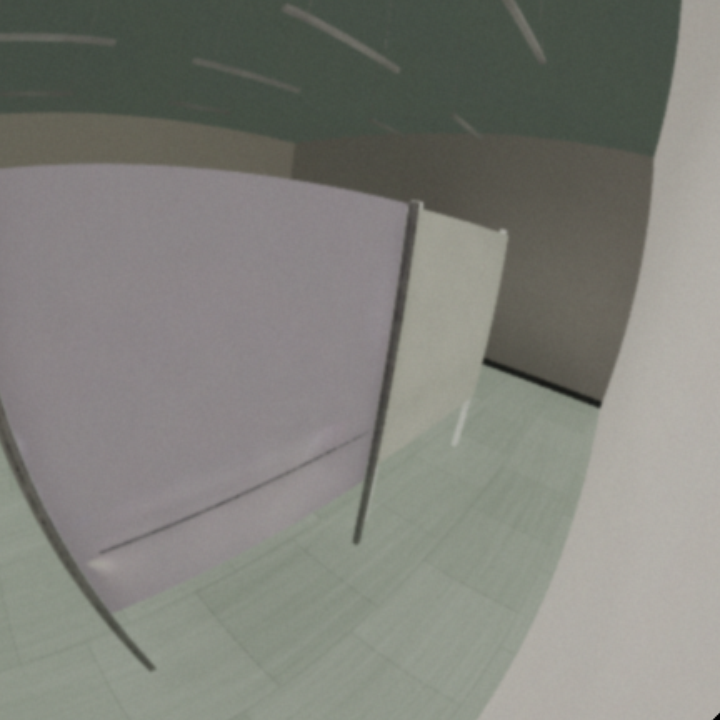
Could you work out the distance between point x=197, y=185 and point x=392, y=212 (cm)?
71.0 cm
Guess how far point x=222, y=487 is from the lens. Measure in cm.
98.8 cm
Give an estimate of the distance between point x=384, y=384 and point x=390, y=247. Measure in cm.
54.6 cm
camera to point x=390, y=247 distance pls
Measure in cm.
123.6 cm
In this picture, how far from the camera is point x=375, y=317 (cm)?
130.0 cm
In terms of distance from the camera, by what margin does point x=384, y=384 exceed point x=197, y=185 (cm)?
80.7 cm
